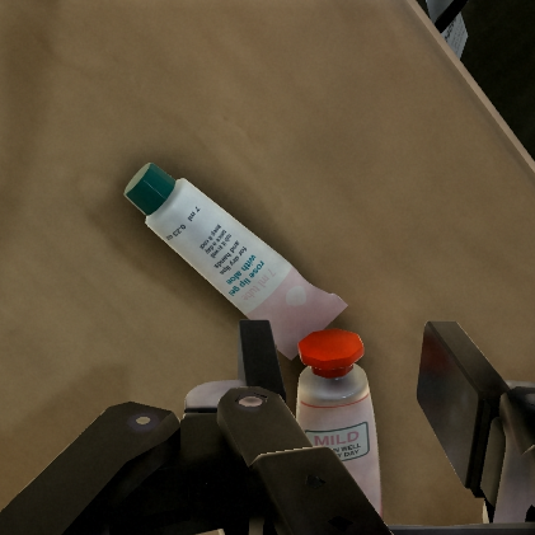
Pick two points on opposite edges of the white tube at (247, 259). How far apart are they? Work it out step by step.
Real size ≈ 1.8 cm
Endpoints: (221, 292), (263, 241)
Apparent size = √((263 - 221)² + (292 - 241)²) = 66 px
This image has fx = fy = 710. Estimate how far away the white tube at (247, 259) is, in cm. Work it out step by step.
Distance from the camera = focal length × real size / apparent size = 710 × 1.8 / 66 = 19.4 cm
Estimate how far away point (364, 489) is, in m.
0.221
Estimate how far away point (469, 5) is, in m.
0.888
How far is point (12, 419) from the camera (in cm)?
21.6
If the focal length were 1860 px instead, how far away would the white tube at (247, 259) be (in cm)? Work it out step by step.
Distance from the camera = focal length × real size / apparent size = 1860 × 1.8 / 66 = 50.7 cm
